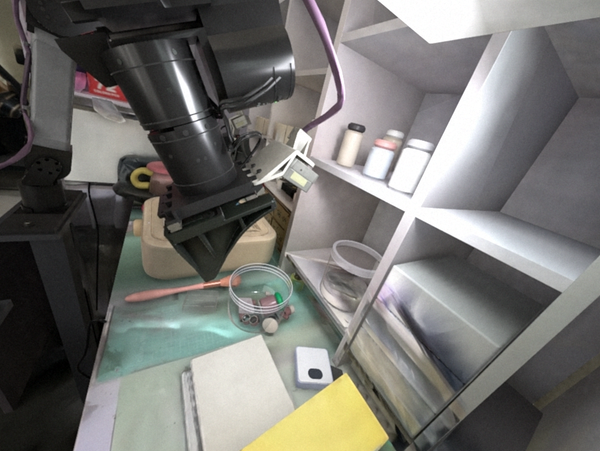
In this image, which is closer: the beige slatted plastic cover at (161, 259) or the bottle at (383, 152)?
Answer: The bottle
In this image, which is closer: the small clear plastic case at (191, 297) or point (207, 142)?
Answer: Point (207, 142)
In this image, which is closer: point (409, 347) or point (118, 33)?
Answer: Point (118, 33)
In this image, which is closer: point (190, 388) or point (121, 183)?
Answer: Point (190, 388)
